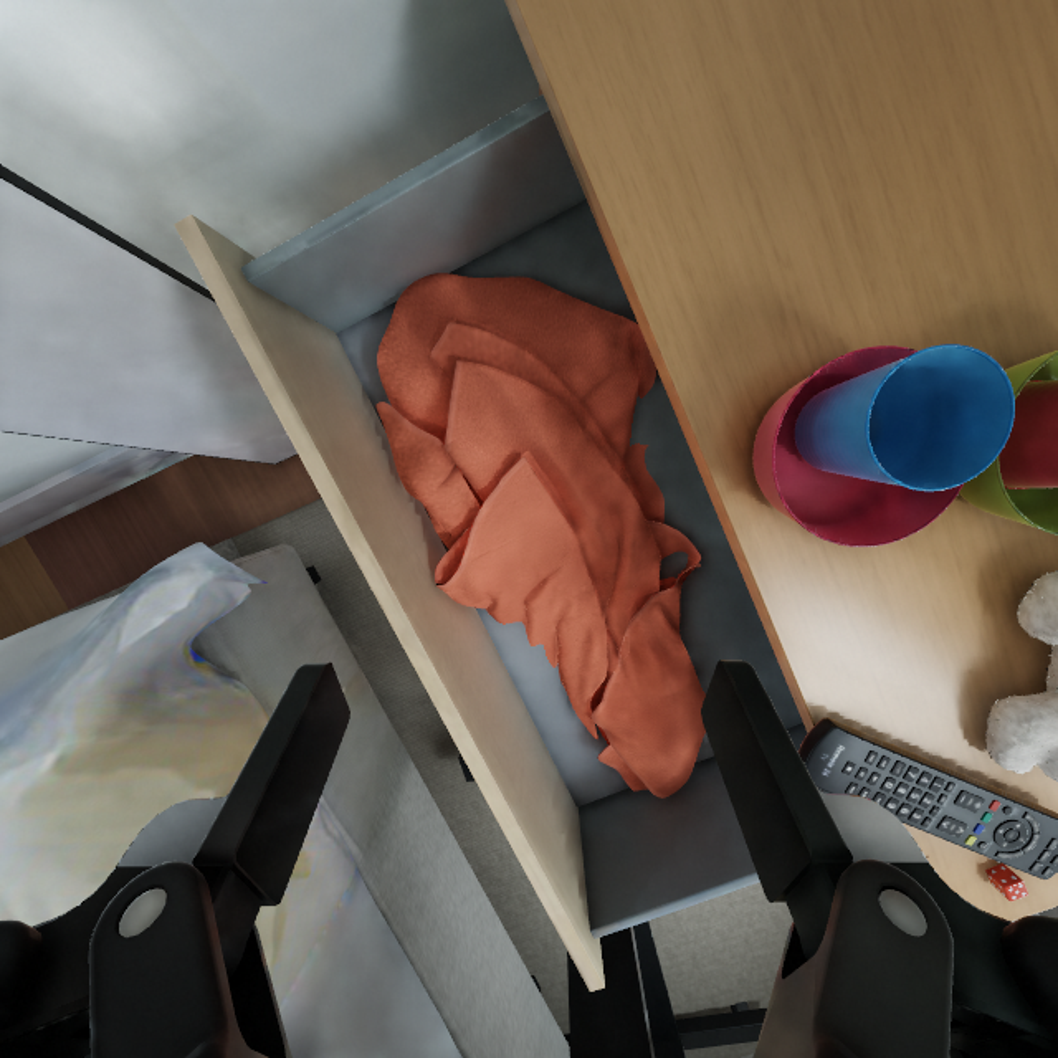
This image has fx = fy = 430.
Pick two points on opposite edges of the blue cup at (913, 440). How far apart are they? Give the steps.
Actual size: about 7.2 cm
Edges: (883, 365), (934, 490)
Size in pixels = sqrt((934 - 883)^2 + (490 - 365)^2) = 135 px
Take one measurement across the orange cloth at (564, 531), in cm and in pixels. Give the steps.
Actual size: about 28.4 cm
Edges: (439, 561), (664, 508)
Size in pixels = sqrt((664 - 439)^2 + (561 - 508)^2) = 231 px
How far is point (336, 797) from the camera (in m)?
0.782
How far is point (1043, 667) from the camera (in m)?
0.323
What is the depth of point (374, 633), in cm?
111.4
